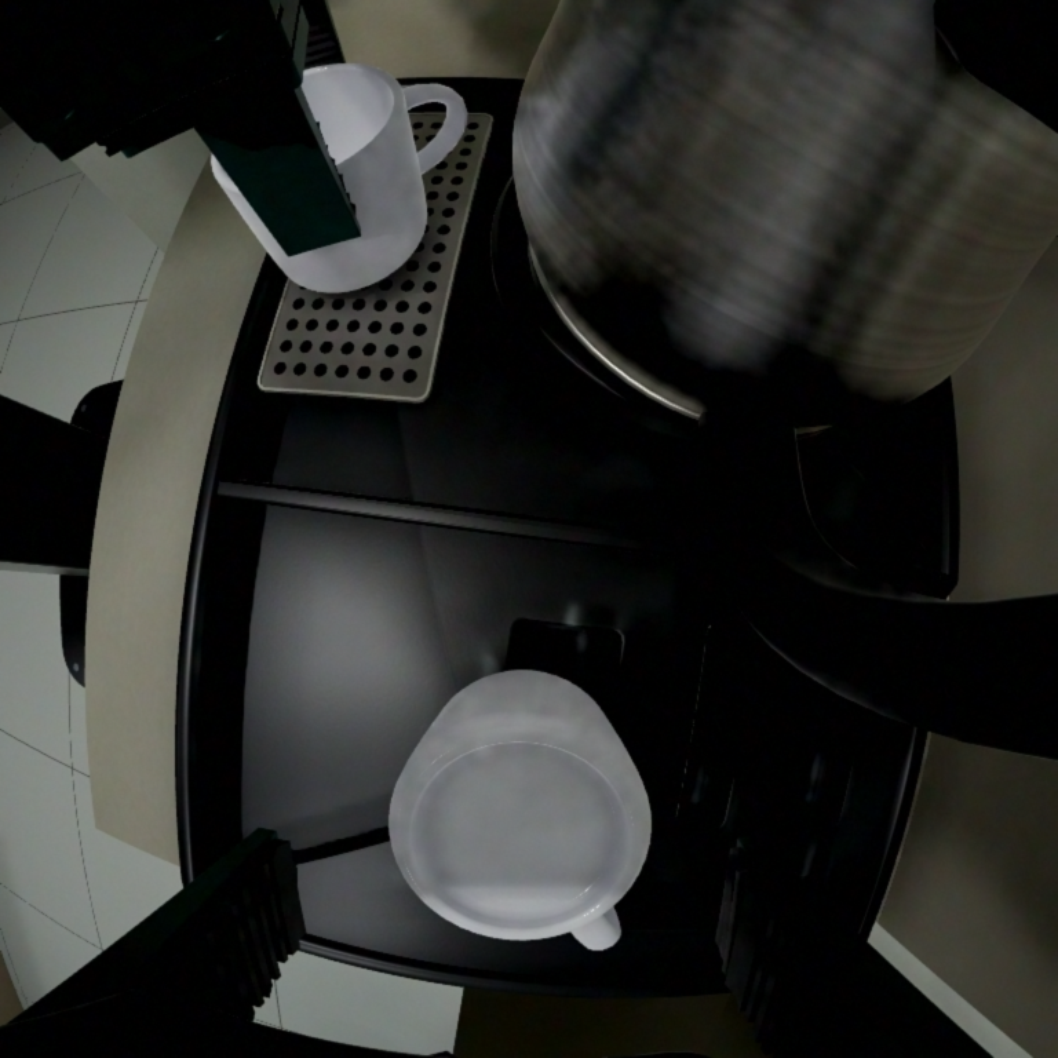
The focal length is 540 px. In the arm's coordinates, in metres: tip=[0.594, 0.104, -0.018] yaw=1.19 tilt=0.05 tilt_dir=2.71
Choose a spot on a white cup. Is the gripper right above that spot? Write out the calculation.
White cup: pixel (496, 790)
Spot straight below the gripper: (509, 833)
Offset right in the image ≈ -0.003 m
Offset up in the image ≈ 0.012 m
Image right, in the arm's axes = (cos(yaw), sin(yaw)) = (cos(1.19), sin(1.19)) = (0.372, 0.928)
Image up, in the arm's axes = (-sin(yaw), cos(yaw)) = (-0.928, 0.372)
Move = offset right × image right + offset up × image up = -0.003 × (0.372, 0.928) + 0.012 × (-0.928, 0.372) = (-0.012, 0.002) m
Goal = tip + move = (0.594, 0.104) + (-0.012, 0.002) = (0.582, 0.106) m
Distance to move = √((-0.012)² + 0.002²) = 0.012 m
Lined up (within 0.02 m)? 0.012 < 0.02, so yes
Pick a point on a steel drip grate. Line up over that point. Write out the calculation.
Steel drip grate: pixel (316, 327)
Spot straight below the gripper: (509, 833)
Offset right in the image ≈ -0.080 m
Offset up in the image ≈ 0.160 m
Image right, in the arm's axes = (cos(yaw), sin(yaw)) = (cos(1.19), sin(1.19)) = (0.372, 0.928)
Image up, in the arm's axes = (-sin(yaw), cos(yaw)) = (-0.928, 0.372)
Move = offset right × image right + offset up × image up = -0.080 × (0.372, 0.928) + 0.160 × (-0.928, 0.372) = (-0.178, -0.015) m
Goal = tip + move = (0.594, 0.104) + (-0.178, -0.015) = (0.416, 0.089) m
Distance to move = √((-0.178)² + (-0.015)²) = 0.179 m
Lined up to begin with (within 0.02 m)? 0.179 ≥ 0.02, so no
